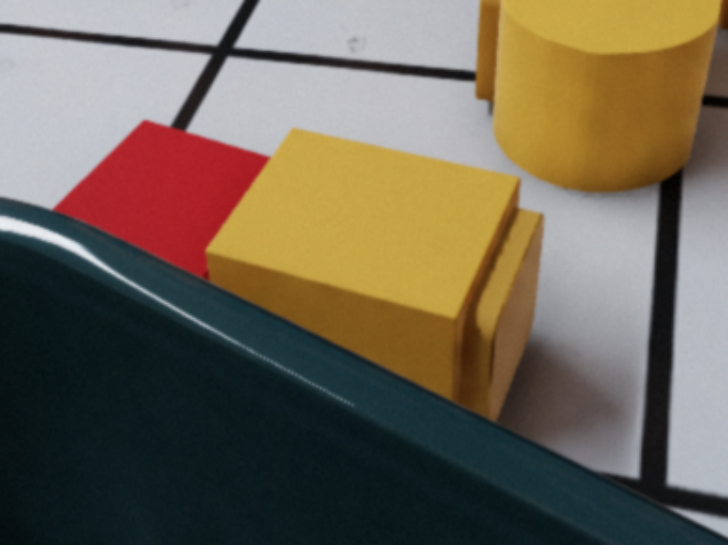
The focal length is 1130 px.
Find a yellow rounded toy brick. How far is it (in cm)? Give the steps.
Position in the image: (614, 12)
Opposite edges: (479, 12), (710, 58)
Apparent size = √((710 - 479)² + (58 - 12)²) = 236 px
True size ≈ 4.3 cm
Depth = focal length × true size / apparent size = 1130 × 4.3 / 236 = 20.6 cm
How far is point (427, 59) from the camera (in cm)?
25.4
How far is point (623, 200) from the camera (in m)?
0.213
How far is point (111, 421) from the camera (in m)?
0.123
